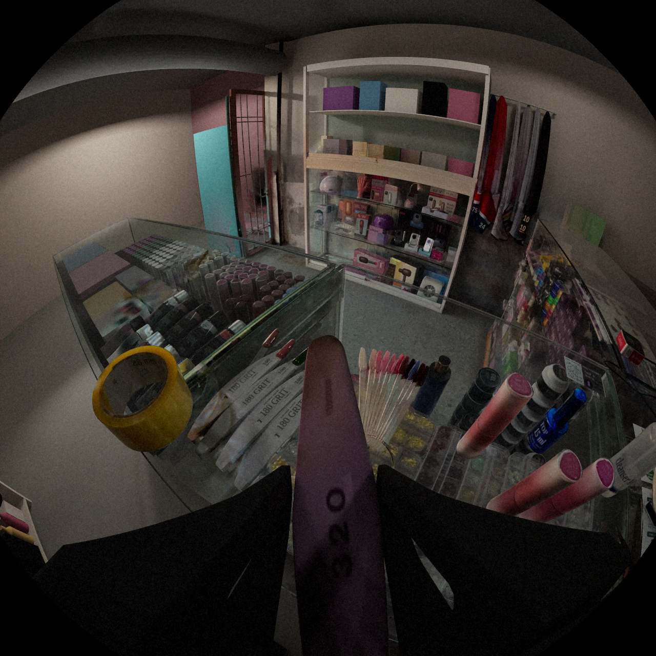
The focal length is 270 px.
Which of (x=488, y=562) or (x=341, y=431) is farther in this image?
(x=341, y=431)

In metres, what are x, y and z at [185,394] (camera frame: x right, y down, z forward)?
(-0.142, 0.066, 0.234)

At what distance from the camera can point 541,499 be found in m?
0.11

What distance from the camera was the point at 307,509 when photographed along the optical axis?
72 mm

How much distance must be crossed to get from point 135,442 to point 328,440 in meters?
0.21

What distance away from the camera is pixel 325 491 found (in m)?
0.08

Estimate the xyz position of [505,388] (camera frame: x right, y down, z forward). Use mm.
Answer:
(124, 42, 155)

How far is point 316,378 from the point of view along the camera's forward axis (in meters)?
0.12

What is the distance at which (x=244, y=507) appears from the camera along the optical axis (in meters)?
0.04

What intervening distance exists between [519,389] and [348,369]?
0.425 ft

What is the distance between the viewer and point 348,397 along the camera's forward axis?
0.11 m

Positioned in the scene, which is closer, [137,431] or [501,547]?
[501,547]

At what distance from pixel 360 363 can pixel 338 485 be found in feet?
0.72

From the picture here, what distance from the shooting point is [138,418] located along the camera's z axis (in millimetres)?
181

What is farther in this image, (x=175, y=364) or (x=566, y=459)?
(x=175, y=364)

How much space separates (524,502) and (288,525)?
0.556 feet

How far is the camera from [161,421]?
0.20 metres
